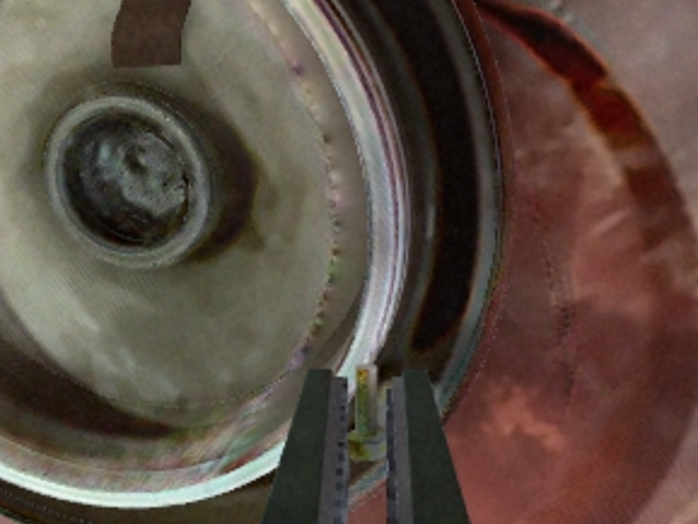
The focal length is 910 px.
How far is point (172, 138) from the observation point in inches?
8.71

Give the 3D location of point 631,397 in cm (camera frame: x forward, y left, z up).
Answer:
(22.9, -7.2, -3.5)

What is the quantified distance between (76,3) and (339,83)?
0.085 metres

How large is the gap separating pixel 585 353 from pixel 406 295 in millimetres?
54

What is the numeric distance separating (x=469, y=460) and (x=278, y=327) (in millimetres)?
63

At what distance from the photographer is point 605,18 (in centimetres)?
20.3

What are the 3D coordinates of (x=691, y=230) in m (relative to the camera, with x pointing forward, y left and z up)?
(0.213, -0.081, 0.007)

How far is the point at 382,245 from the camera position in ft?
0.603

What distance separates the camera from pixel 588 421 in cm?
23.4

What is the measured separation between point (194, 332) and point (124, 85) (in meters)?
0.066

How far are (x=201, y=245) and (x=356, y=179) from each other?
0.045m

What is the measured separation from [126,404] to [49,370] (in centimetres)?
2.5

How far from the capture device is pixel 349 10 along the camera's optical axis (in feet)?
0.607

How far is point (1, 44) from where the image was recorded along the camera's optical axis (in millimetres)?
231

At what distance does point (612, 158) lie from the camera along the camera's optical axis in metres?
0.212

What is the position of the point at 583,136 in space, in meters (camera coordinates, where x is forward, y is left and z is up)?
(0.212, -0.055, 0.029)

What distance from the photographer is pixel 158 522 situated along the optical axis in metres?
0.243

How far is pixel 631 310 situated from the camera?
0.222 metres
